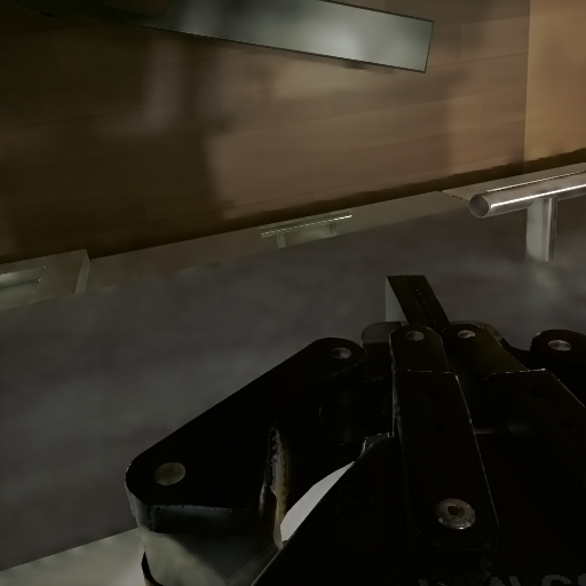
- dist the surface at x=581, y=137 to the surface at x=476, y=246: 1092 millimetres
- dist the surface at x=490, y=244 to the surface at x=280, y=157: 773 millimetres
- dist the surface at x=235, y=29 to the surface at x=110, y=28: 201 millimetres
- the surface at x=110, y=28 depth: 844 millimetres
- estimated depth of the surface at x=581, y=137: 1160 millimetres
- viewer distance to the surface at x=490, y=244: 261 millimetres
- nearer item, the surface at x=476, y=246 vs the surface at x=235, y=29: The surface at x=476, y=246
